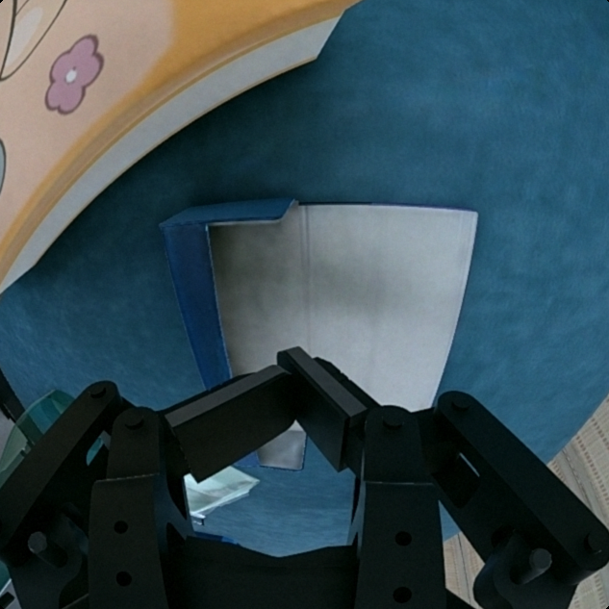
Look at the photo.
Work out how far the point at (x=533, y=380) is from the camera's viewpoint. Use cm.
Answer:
17.3 centimetres
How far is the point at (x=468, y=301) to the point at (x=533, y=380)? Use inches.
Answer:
4.2 inches
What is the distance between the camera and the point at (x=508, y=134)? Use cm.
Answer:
10.0 centimetres
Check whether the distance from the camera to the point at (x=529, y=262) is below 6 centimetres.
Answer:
no
